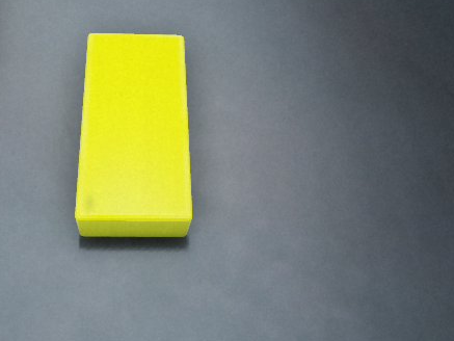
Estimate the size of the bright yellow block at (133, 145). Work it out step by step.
True size ≈ 6.2 cm
Endpoints: (133, 34), (133, 237)
Apparent size = 237 − 34 = 203 px
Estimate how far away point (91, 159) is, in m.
0.14
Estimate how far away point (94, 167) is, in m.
0.14
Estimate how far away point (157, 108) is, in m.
0.15
